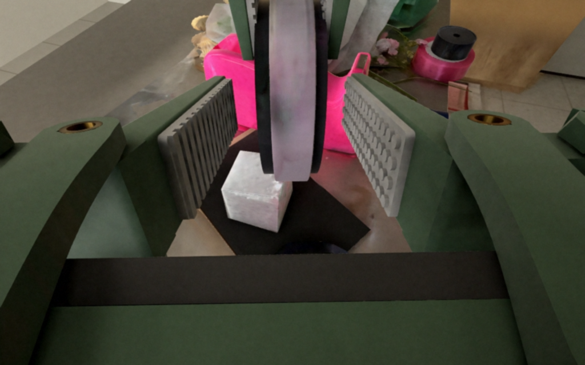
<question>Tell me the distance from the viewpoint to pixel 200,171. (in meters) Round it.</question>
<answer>0.07 m</answer>
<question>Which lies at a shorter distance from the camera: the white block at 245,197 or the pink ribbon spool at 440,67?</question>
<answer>the white block</answer>
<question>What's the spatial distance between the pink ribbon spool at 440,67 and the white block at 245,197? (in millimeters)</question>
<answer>336 mm</answer>
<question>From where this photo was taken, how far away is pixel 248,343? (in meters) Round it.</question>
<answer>0.02 m</answer>
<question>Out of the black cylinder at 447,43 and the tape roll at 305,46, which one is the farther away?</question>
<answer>the black cylinder</answer>
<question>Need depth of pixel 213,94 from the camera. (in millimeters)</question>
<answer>88 mm</answer>
